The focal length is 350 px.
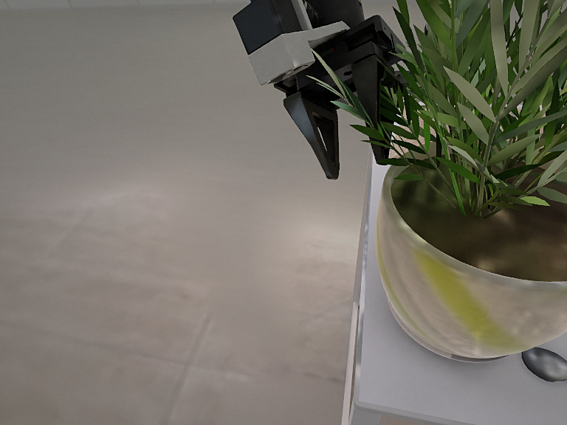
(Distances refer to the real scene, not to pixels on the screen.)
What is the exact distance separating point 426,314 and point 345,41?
22.4 centimetres

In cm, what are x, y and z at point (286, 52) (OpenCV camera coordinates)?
(0.2, -9.6, 21.0)

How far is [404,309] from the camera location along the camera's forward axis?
1.020 feet

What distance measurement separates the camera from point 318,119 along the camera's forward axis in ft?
1.083

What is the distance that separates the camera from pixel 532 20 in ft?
0.508

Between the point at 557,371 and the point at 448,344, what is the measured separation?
4.52 inches

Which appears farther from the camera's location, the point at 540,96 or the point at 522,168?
the point at 540,96

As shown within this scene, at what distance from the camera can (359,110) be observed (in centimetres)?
25.3

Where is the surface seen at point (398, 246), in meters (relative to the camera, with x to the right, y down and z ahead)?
(0.090, 0.026, 0.274)

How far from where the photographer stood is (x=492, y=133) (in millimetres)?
188

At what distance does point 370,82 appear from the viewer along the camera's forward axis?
0.837ft

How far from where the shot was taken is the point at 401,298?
11.86 inches

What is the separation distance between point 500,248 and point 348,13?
21.5 centimetres

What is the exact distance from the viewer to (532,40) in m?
0.159

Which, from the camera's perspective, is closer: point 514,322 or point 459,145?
point 459,145

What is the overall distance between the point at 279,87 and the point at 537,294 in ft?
0.805

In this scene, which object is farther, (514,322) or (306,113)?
(306,113)
